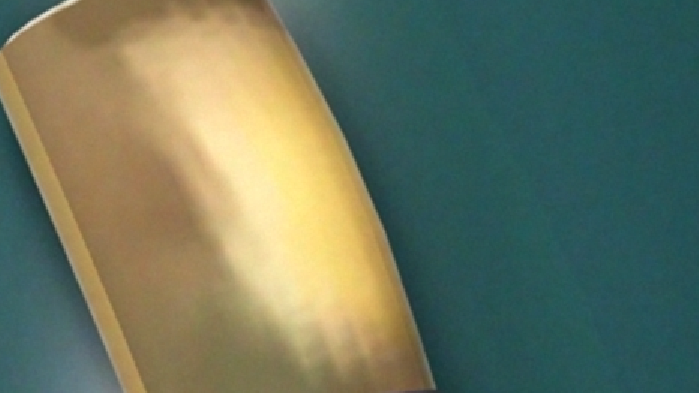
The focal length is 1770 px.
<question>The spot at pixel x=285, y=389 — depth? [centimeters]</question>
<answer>About 16.9 centimetres.</answer>
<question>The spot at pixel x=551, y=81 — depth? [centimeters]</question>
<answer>About 20.4 centimetres.</answer>
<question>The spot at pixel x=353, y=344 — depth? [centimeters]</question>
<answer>About 17.2 centimetres.</answer>
